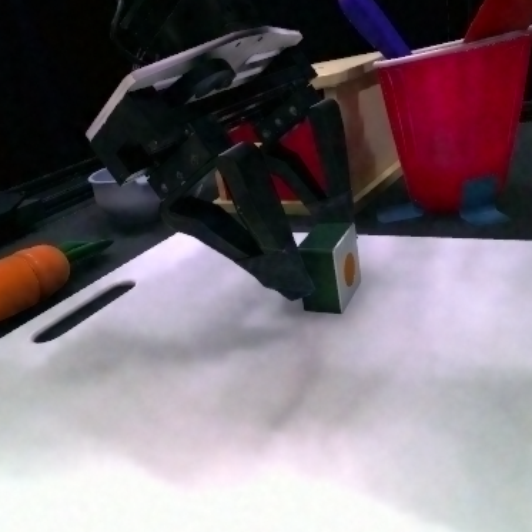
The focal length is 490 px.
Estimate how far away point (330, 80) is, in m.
0.35
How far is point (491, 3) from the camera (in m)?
0.26
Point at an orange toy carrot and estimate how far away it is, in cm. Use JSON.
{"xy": [50, 266], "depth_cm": 35.5}
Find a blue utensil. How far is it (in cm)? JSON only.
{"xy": [385, 43], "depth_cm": 34.4}
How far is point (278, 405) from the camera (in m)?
0.20
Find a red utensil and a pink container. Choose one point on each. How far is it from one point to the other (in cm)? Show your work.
Red utensil: pixel (504, 4), depth ~ 26.6 cm
Pink container: pixel (440, 106), depth ~ 30.8 cm
Difference in the image plane ~ 4.4 cm
Depth difference = 30.8 - 26.6 = 4.2 cm
Straight-line distance = sqrt(difference in the image plane**2 + depth difference**2) = sqrt(4.4**2 + 4.2**2) = 6.1 cm
